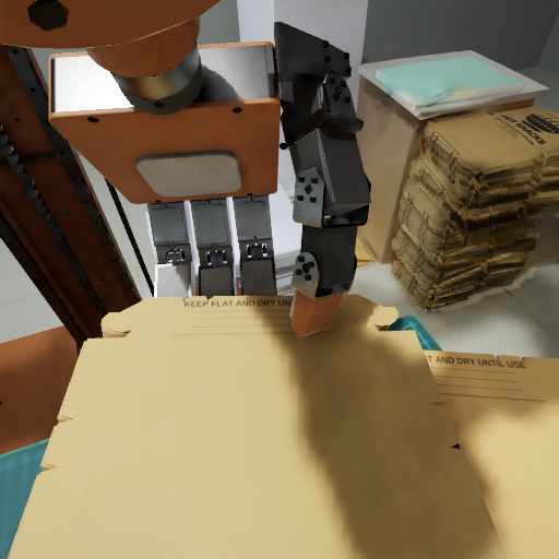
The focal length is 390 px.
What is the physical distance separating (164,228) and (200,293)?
64 mm

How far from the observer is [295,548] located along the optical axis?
0.19 meters

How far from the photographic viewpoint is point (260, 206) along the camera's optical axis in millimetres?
338

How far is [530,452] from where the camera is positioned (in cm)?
25.5

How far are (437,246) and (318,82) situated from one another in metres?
0.99

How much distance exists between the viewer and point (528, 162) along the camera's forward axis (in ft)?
3.12

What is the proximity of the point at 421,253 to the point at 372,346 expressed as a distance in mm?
1014

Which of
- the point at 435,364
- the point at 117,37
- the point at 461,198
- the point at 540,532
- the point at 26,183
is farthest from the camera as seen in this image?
the point at 461,198

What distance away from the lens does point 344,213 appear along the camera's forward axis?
24.9 cm

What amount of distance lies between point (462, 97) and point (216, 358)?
1072mm

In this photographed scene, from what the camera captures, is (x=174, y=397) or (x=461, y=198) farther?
(x=461, y=198)

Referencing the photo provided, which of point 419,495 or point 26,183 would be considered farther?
point 26,183

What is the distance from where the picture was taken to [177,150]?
235 mm

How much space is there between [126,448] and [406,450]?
157mm

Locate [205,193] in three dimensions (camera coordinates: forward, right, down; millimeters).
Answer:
(296, -55, -64)

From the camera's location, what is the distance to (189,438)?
223mm

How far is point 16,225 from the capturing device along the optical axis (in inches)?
23.32

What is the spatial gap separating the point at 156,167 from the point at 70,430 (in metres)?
0.16

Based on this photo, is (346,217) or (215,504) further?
(346,217)

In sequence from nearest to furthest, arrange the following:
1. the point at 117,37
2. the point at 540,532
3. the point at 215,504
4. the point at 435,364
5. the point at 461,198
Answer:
the point at 117,37 < the point at 215,504 < the point at 540,532 < the point at 435,364 < the point at 461,198

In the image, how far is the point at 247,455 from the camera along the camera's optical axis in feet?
0.71

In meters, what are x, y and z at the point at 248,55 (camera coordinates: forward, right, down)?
(0.200, -0.016, -0.114)

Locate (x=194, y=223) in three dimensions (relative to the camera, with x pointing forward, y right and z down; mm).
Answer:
(342, -74, -49)
